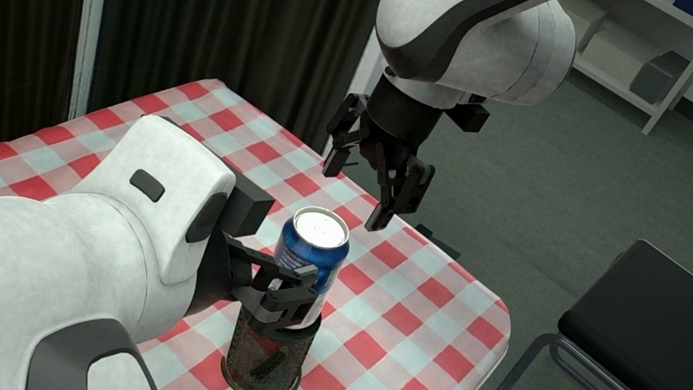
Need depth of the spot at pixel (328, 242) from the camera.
about 66.4 cm

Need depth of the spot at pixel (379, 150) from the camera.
about 77.9 cm

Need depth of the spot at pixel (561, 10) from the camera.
about 63.4 cm

